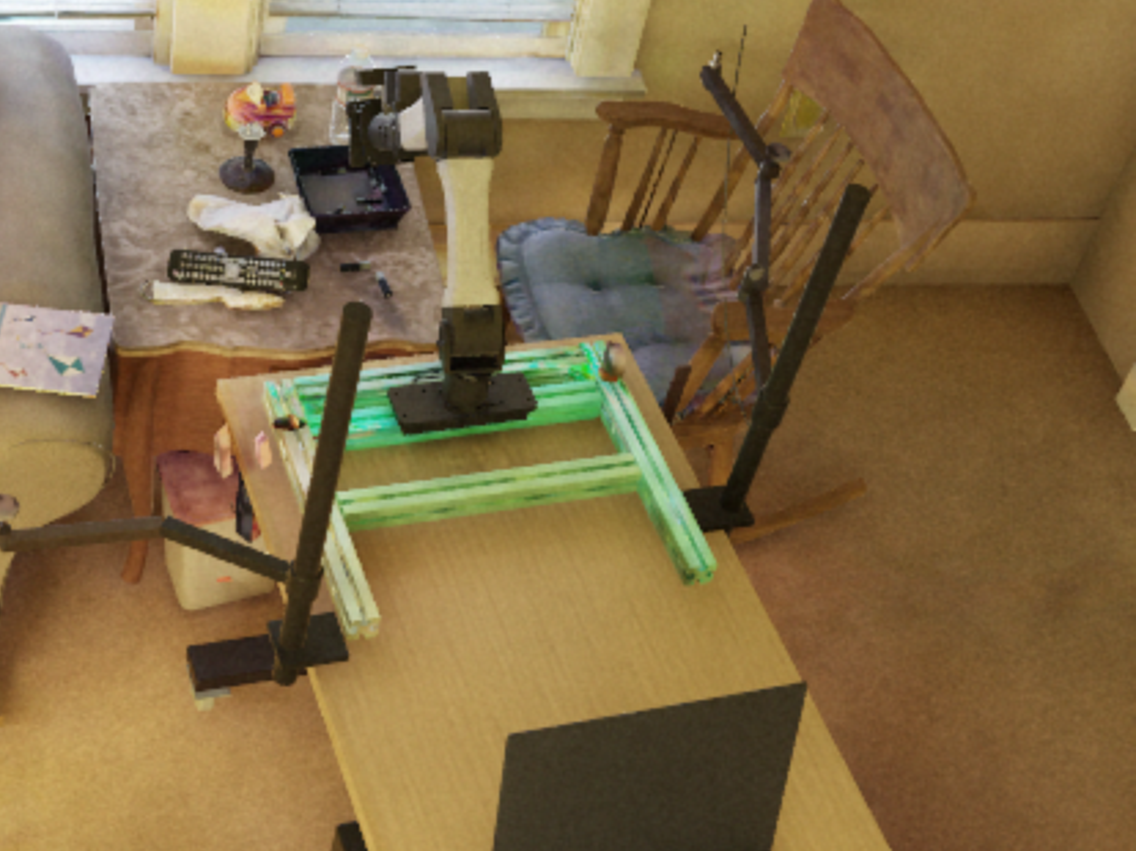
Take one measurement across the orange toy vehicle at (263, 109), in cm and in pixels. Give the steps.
Actual span ≈ 12.2 cm
Opposite edges: (222, 109), (295, 109)
Span in pixels = 295 - 222 = 73 px
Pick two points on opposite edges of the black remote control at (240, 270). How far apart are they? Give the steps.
Actual span ≈ 22.2 cm
Opposite edges: (167, 264), (309, 277)
Span in pixels = √((309 - 167)² + (277 - 264)²) = 143 px
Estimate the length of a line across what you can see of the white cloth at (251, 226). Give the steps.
Actual span ≈ 18.3 cm
Opposite edges: (200, 226), (312, 226)
Span in pixels = 312 - 200 = 112 px
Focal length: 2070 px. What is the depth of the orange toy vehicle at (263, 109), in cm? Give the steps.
Distance = focal length × actual span / span in pixels = 2070 × 12.2 / 73 = 345.9 cm
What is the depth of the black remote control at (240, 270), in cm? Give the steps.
Distance = focal length × actual span / span in pixels = 2070 × 22.2 / 143 = 321.4 cm
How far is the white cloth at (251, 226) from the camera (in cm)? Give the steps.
Distance = focal length × actual span / span in pixels = 2070 × 18.3 / 112 = 338.2 cm
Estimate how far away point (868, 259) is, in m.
4.30
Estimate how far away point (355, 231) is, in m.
3.35
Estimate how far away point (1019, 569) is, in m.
3.83
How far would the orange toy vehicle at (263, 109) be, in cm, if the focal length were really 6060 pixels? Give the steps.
Distance = focal length × actual span / span in pixels = 6060 × 12.2 / 73 = 1012.8 cm
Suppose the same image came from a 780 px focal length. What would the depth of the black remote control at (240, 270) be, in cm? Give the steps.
Distance = focal length × actual span / span in pixels = 780 × 22.2 / 143 = 121.1 cm
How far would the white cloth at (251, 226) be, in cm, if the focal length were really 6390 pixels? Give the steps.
Distance = focal length × actual span / span in pixels = 6390 × 18.3 / 112 = 1044.1 cm
